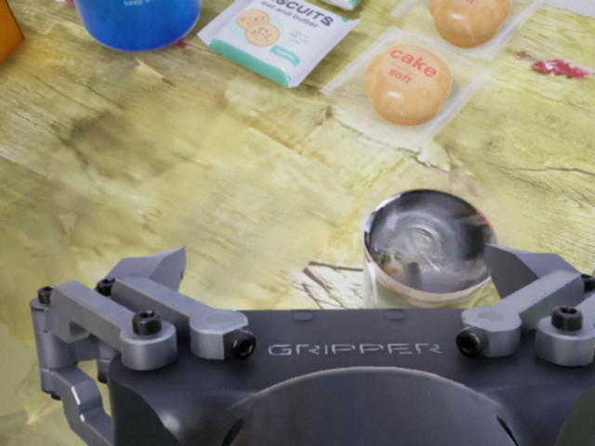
Prompt: How should the jaws travel relative to themselves to get to the point at (452, 272)? (Unit: centimeters)
Response: The end effector reaches the point at (452, 272) with its fingertips after moving 7.1 cm to the right, 5.2 cm down and 11.0 cm forward.

Prompt: What direction, left or right, puts the gripper in line with the wrapped orange cake seen at (427, 84)?
Response: The wrapped orange cake seen at (427, 84) lies to the gripper's right.

Prompt: What translation of the gripper, in its own frame, lands the fingertips on the white green biscuit pack seen at (277, 46)? (Unit: centimeters)
Response: Seen from the gripper's frame, the fingertips reach the white green biscuit pack seen at (277, 46) by moving 3.2 cm to the left, 6.9 cm up and 29.2 cm forward.

